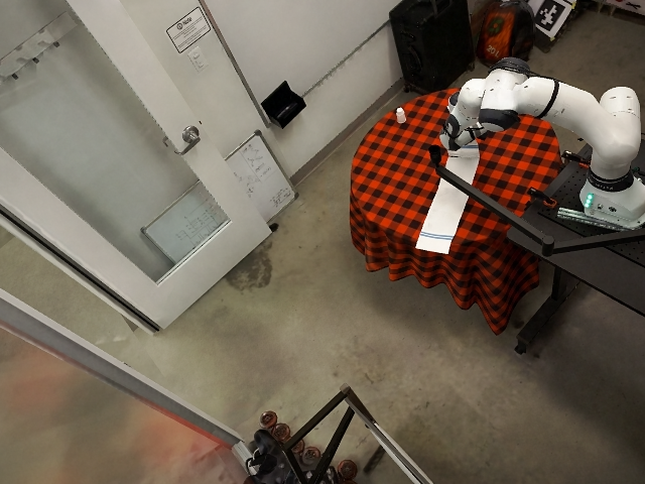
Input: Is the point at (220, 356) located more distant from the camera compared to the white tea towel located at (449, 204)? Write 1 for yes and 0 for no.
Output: 1
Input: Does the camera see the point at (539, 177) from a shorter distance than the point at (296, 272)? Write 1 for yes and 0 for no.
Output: 1
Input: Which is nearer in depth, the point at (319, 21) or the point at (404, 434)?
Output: point at (404, 434)
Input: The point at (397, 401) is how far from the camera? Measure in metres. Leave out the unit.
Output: 2.64
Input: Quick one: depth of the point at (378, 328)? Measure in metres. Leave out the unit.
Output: 2.89
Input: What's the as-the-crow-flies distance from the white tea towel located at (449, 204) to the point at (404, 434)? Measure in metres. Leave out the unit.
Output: 1.12
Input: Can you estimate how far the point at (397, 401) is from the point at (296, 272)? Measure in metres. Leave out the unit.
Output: 1.00
